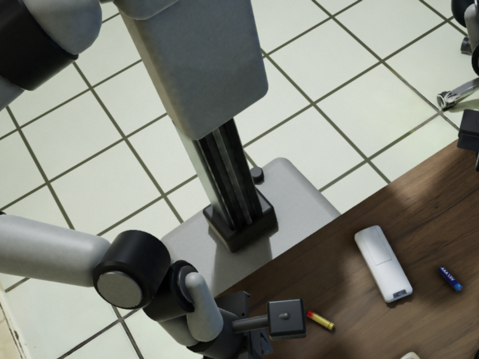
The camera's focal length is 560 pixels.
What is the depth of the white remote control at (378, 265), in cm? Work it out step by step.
Physical size ≈ 4.5 cm
Endpoints: (369, 270), (396, 257)
Apparent size = sqrt((396 - 369)^2 + (270 - 257)^2) = 30 px
Distance = focal length * physical size / apparent size = 560 * 4.5 / 30 = 84.0 cm
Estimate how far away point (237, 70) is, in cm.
86.9
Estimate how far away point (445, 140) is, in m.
1.85
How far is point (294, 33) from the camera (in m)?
2.17
